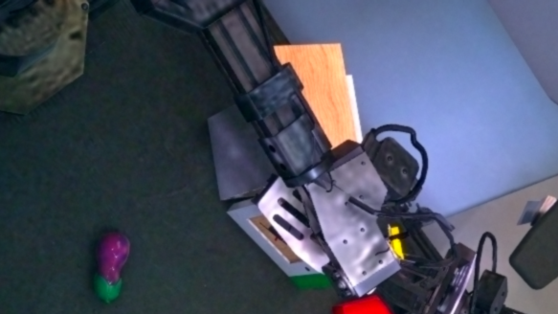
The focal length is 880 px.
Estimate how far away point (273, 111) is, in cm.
66.8
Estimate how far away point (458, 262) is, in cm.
106.3
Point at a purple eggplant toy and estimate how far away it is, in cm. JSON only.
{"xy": [106, 288], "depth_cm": 100.8}
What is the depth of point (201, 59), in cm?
112.9
